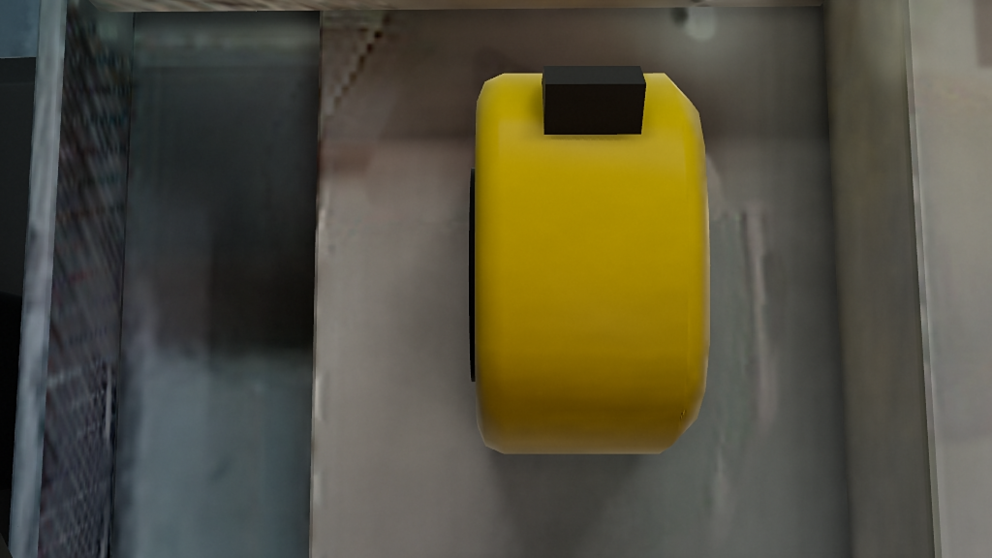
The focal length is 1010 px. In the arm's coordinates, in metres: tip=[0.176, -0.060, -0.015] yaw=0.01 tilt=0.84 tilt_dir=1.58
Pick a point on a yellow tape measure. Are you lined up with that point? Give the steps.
Yellow tape measure: at (545, 273)
Spot straight below the gripper: (582, 355)
Offset right in the image ≈ -0.005 m
Offset up in the image ≈ 0.010 m
Image right, in the arm's axes = (cos(yaw), sin(yaw)) = (cos(0.01), sin(0.01)) = (1.000, 0.010)
Image up, in the arm's axes = (-sin(yaw), cos(yaw)) = (-0.010, 1.000)
Move = offset right × image right + offset up × image up = -0.005 × (1.000, 0.010) + 0.010 × (-0.010, 1.000) = (-0.005, 0.010) m
Goal = tip + move = (0.176, -0.060) + (-0.005, 0.010) = (0.171, -0.050) m
Length of the move = √((-0.005)² + 0.010²) = 0.011 m
Lined up (within 0.02 m)? 0.011 < 0.02, so yes
